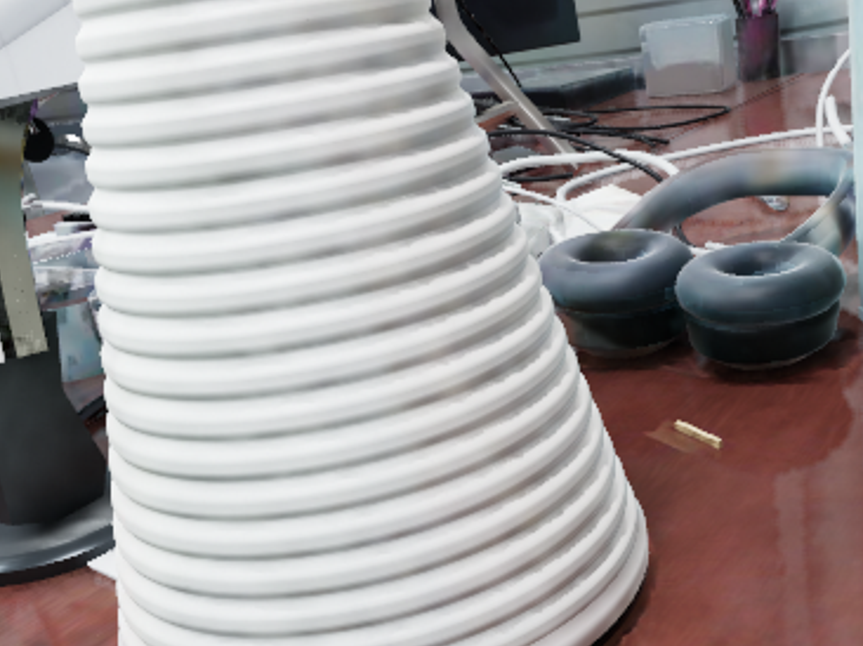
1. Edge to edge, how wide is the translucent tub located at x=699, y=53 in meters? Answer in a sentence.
The real width of the translucent tub located at x=699, y=53 is about 0.133m.
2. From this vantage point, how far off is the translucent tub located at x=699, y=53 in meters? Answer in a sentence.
The translucent tub located at x=699, y=53 lies at roughly 1.531m from the camera.
